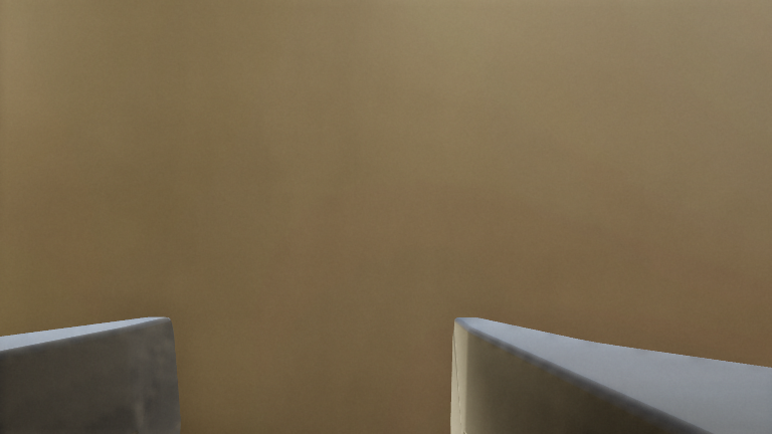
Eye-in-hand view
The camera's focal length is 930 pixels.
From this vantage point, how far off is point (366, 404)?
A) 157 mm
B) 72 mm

A) 157 mm

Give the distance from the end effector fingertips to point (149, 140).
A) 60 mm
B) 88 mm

A) 60 mm

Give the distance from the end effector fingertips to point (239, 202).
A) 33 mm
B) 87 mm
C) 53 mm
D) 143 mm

C) 53 mm

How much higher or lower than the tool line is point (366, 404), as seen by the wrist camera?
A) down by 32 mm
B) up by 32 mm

A) down by 32 mm

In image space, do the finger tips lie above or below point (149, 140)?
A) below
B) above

A) below

